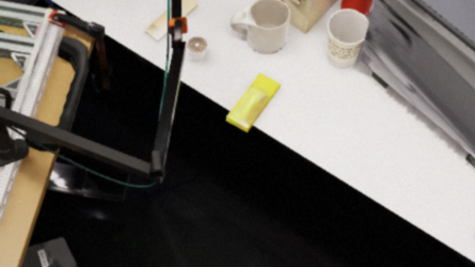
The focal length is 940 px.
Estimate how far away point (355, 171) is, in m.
1.88
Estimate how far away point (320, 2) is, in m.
1.98
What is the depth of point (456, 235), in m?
1.83
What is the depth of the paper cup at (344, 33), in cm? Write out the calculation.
True span ~ 13.3 cm
Edge pixels: (336, 68), (351, 9)
Span in the image = sqrt((351 - 336)**2 + (68 - 9)**2) = 61 px
Distance from the camera = focal length * true span / span in the image = 940 * 13.3 / 61 = 205.0 cm
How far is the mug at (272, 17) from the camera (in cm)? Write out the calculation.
True span ~ 11.9 cm
Edge pixels: (247, 41), (286, 4)
Span in the image = sqrt((286 - 247)**2 + (41 - 4)**2) = 54 px
Distance from the camera = focal length * true span / span in the image = 940 * 11.9 / 54 = 207.1 cm
